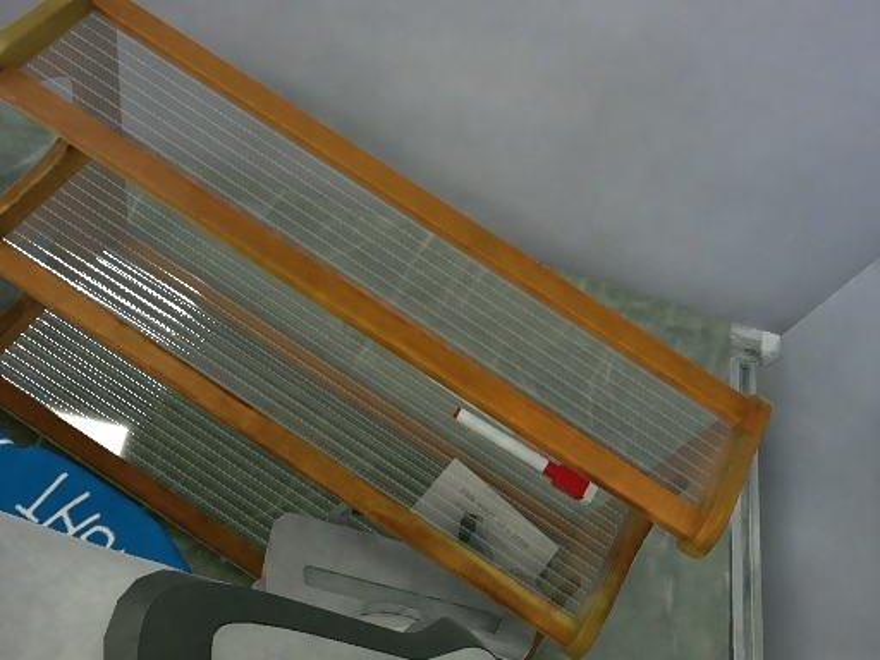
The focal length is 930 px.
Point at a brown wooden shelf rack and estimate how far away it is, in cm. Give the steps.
Location: (222, 385)
Opposite edges: (19, 180), (632, 565)
Apparent size = sqrt((632 - 19)^2 + (565 - 180)^2) = 724 px
Physical size ≈ 49.8 cm
Depth = focal length * physical size / apparent size = 930 * 49.8 / 724 = 64.0 cm
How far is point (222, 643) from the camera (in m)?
0.349
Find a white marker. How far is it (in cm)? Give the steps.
Location: (540, 464)
Opposite edges: (455, 411), (544, 466)
Apparent size = sqrt((544 - 455)^2 + (466 - 411)^2) = 105 px
Physical size ≈ 7.3 cm
Depth = focal length * physical size / apparent size = 930 * 7.3 / 105 = 64.7 cm
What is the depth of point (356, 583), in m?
0.645
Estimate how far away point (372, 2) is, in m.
0.695
